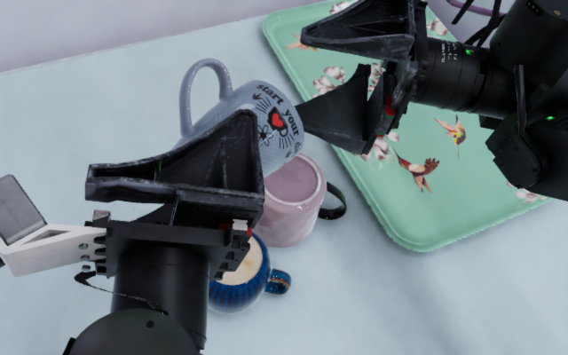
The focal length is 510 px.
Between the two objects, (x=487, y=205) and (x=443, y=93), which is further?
(x=487, y=205)

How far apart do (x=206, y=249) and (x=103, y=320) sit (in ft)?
0.317

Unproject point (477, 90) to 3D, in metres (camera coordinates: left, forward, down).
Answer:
(-0.161, 0.420, -0.072)

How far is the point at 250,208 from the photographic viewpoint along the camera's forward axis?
0.292 metres

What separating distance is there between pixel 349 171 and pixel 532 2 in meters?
0.335

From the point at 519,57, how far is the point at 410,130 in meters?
0.349

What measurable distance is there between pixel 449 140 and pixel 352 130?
1.110 feet

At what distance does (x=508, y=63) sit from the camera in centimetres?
39.8

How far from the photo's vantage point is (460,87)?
418mm

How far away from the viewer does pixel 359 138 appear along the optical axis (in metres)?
0.448

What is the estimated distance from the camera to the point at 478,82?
417mm

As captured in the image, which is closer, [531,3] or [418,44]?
[531,3]

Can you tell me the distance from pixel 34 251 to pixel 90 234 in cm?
3.0

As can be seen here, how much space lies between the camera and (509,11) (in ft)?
1.281

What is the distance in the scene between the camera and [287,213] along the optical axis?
0.538 metres

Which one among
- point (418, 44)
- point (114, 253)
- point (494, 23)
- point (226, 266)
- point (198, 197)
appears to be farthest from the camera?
point (494, 23)

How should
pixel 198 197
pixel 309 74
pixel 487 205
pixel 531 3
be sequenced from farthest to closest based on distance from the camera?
1. pixel 309 74
2. pixel 487 205
3. pixel 531 3
4. pixel 198 197

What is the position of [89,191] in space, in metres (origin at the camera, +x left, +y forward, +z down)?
(0.107, 0.277, 0.008)

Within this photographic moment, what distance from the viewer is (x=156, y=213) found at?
1.217 ft

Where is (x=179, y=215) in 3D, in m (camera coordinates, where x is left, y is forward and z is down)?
(0.061, 0.298, 0.022)

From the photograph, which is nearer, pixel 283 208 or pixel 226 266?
pixel 226 266

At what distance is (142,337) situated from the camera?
211 millimetres

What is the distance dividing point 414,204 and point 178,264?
438 mm
